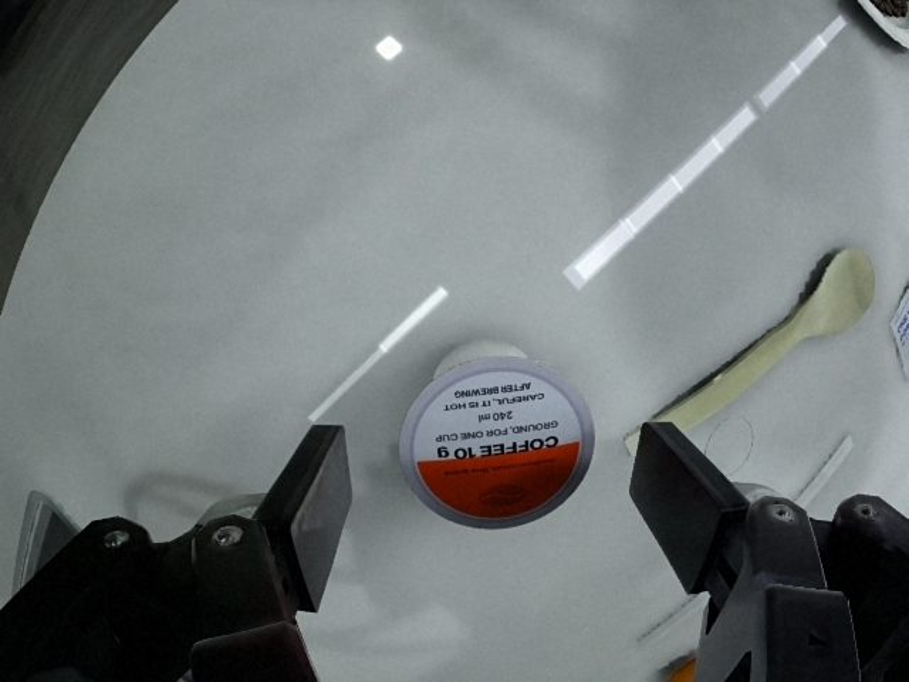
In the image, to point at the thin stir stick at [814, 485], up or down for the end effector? down
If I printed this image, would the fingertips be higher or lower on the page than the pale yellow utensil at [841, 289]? lower
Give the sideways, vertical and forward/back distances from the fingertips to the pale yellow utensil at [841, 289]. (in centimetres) right 16.9 centimetres, up 4.1 centimetres and forward 4.5 centimetres
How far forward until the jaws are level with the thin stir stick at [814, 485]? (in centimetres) about 4.3 centimetres
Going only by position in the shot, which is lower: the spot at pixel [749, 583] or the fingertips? the spot at pixel [749, 583]
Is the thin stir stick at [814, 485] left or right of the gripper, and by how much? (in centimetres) right 18.5 centimetres
